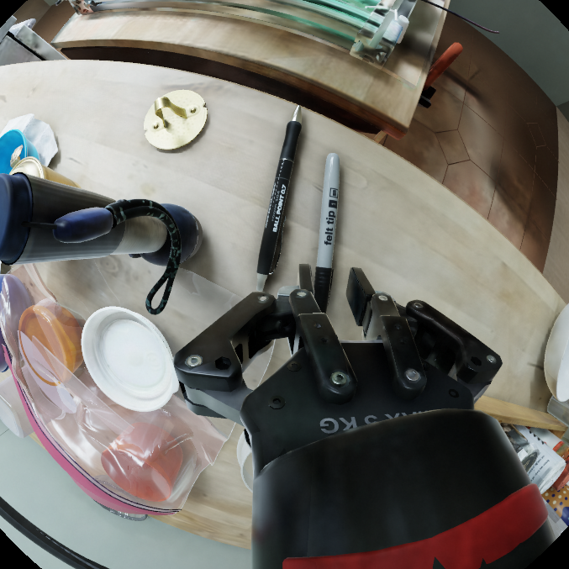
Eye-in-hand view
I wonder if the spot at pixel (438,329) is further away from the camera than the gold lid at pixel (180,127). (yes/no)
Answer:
no
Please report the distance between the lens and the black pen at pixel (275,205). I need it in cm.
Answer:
17.5 centimeters
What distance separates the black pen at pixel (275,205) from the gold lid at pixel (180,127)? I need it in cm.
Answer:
10.5 centimeters
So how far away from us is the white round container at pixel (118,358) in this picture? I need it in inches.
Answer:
7.7 inches
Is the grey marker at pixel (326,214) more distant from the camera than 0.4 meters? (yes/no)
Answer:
no
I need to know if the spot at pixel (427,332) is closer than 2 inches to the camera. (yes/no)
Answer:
no
